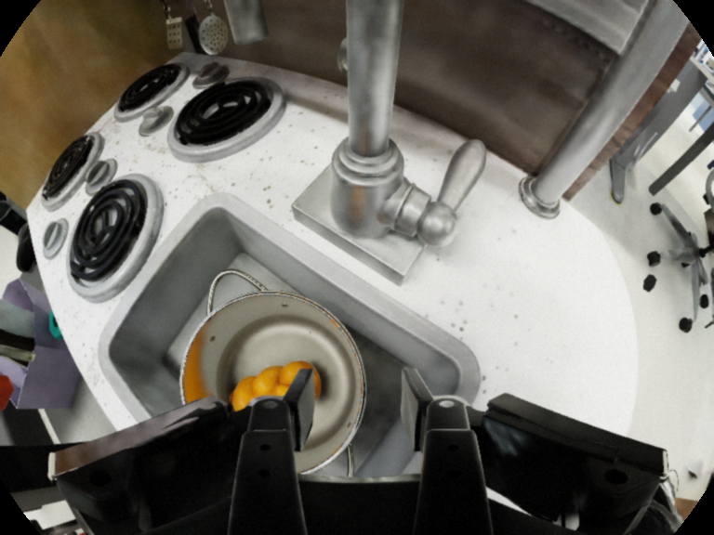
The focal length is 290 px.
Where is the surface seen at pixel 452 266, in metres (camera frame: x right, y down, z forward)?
(0.066, -0.001, 0.190)

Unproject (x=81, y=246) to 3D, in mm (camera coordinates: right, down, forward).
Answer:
(-257, -19, 177)

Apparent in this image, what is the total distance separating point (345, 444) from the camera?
0.497 feet

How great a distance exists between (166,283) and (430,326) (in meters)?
0.207

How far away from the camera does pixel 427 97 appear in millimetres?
223

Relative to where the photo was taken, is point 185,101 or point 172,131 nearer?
point 172,131

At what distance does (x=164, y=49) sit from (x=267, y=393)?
54.8 centimetres

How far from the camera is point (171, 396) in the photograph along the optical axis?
18.9 cm

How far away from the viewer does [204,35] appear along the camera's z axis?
203 mm

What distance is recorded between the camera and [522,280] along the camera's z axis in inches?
7.29

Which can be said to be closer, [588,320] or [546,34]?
[546,34]

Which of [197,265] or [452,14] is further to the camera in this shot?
[197,265]

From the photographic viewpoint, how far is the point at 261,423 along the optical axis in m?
0.066

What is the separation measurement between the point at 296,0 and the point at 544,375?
0.386 m

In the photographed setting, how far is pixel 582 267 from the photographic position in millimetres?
189

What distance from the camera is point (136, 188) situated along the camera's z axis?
7.79 inches

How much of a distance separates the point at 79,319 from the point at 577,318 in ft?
1.399
